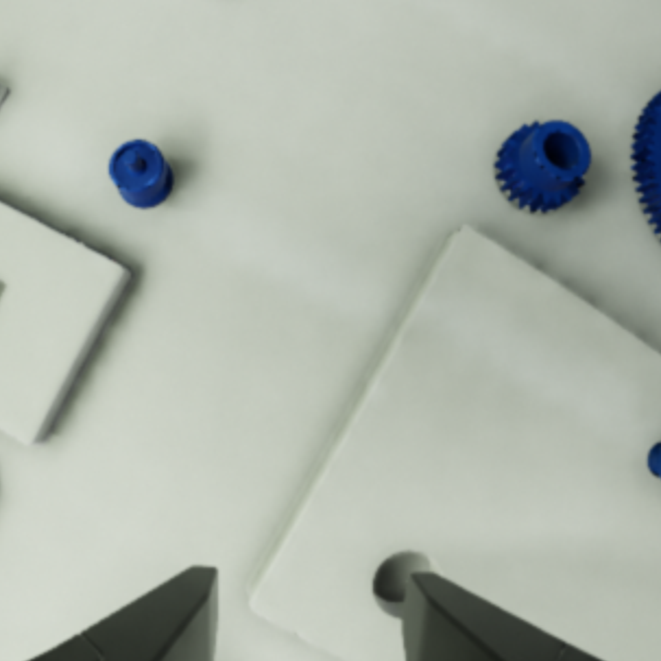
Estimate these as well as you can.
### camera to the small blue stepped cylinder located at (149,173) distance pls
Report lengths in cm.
~16.6 cm.

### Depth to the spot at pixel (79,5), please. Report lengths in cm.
~18.2 cm.

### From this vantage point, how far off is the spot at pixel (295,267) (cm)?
~18.0 cm.

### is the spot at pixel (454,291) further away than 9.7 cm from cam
Yes.

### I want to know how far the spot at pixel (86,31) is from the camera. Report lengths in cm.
~18.1 cm.

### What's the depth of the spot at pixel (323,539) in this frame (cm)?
~16.2 cm.

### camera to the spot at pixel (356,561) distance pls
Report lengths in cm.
~16.2 cm.

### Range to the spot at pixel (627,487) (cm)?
~16.9 cm.

